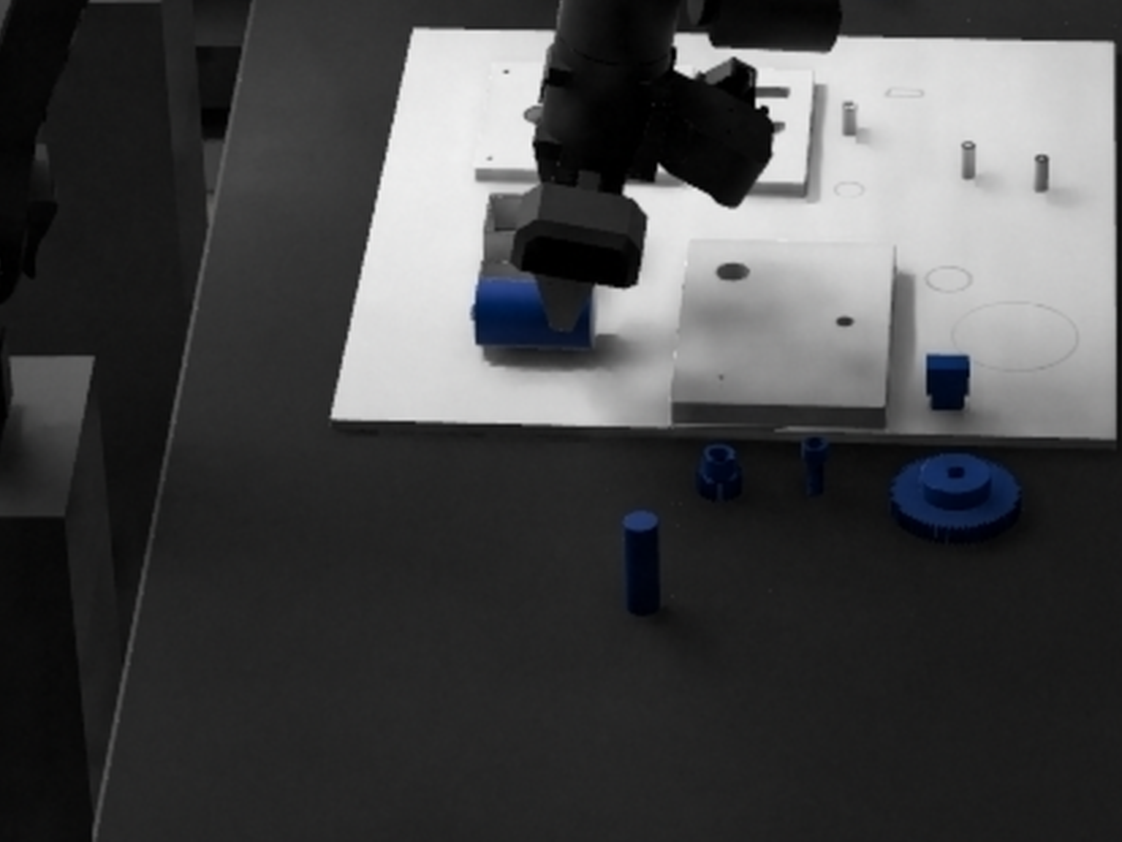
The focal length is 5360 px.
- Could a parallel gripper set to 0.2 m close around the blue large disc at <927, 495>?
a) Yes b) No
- a
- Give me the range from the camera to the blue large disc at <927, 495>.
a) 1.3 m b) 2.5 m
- b
